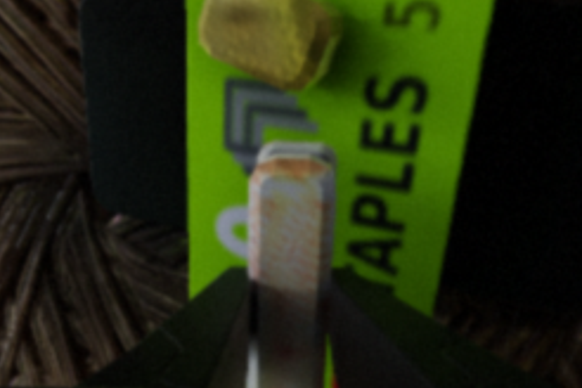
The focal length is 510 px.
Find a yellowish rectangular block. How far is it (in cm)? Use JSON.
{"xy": [270, 43], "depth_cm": 9.9}
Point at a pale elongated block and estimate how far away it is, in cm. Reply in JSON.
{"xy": [287, 209], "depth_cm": 9.1}
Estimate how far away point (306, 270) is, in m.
0.09
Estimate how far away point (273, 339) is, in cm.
10.0
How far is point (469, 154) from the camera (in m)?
0.14
